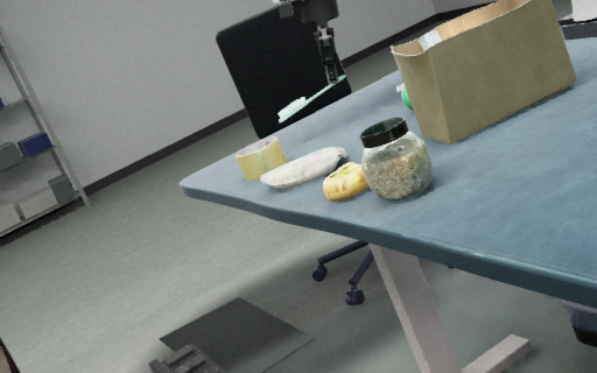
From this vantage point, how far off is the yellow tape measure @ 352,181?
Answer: 1.20 m.
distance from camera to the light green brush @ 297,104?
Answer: 1.67 m.
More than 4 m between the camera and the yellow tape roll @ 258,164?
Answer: No.
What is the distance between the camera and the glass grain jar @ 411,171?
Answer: 1.08 m.
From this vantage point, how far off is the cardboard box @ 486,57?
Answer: 1.24 m.
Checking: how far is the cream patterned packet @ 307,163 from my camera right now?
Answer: 1.39 m.
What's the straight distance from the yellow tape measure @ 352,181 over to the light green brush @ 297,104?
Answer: 0.50 m.
